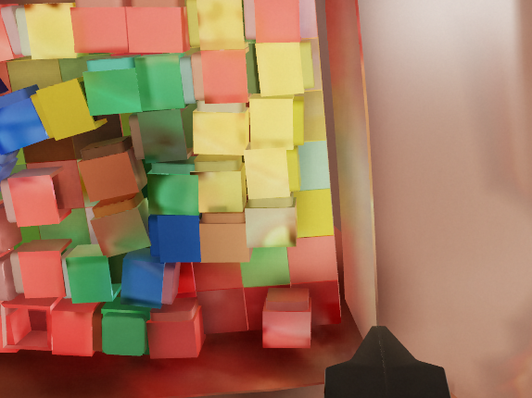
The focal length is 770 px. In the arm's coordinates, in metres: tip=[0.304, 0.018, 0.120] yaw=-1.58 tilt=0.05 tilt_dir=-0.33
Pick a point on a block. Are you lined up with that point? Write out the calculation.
Block: at (87, 266)
Where the gripper would land: (370, 273)
Offset right in the image ≈ -0.086 m
Offset up in the image ≈ 0.001 m
Image right, in the arm's axes = (cos(yaw), sin(yaw)) = (cos(-1.58), sin(-1.58)) = (-0.009, -1.000)
Image up, in the arm's axes = (-sin(yaw), cos(yaw)) = (1.000, -0.009)
Move = offset right × image right + offset up × image up = -0.086 × (-0.009, -1.000) + 0.001 × (1.000, -0.009) = (0.002, 0.086) m
New position = tip + move = (0.304, 0.018) + (0.002, 0.086) = (0.306, 0.104) m
Length of the move = √(0.002² + 0.086²) = 0.086 m
Lined up (within 0.02 m)? 0.086 ≥ 0.02, so no
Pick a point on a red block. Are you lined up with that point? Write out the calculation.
Red block: at (211, 85)
Where the gripper would land: (370, 273)
Offset right in the image ≈ -0.046 m
Offset up in the image ≈ 0.056 m
Image right, in the arm's axes = (cos(yaw), sin(yaw)) = (cos(-1.58), sin(-1.58)) = (-0.009, -1.000)
Image up, in the arm's axes = (-sin(yaw), cos(yaw)) = (1.000, -0.009)
Move = offset right × image right + offset up × image up = -0.046 × (-0.009, -1.000) + 0.056 × (1.000, -0.009) = (0.056, 0.045) m
New position = tip + move = (0.304, 0.018) + (0.056, 0.045) = (0.360, 0.063) m
Length of the move = √(0.056² + 0.045²) = 0.072 m
Lined up (within 0.02 m)? 0.072 ≥ 0.02, so no
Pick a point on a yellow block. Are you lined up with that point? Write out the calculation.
Yellow block: at (289, 77)
Where the gripper would land: (370, 273)
Offset right in the image ≈ -0.024 m
Offset up in the image ≈ 0.058 m
Image right, in the arm's axes = (cos(yaw), sin(yaw)) = (cos(-1.58), sin(-1.58)) = (-0.009, -1.000)
Image up, in the arm's axes = (-sin(yaw), cos(yaw)) = (1.000, -0.009)
Move = offset right × image right + offset up × image up = -0.024 × (-0.009, -1.000) + 0.058 × (1.000, -0.009) = (0.058, 0.023) m
New position = tip + move = (0.304, 0.018) + (0.058, 0.023) = (0.362, 0.041) m
Length of the move = √(0.058² + 0.023²) = 0.062 m
Lined up (within 0.02 m)? 0.062 ≥ 0.02, so no
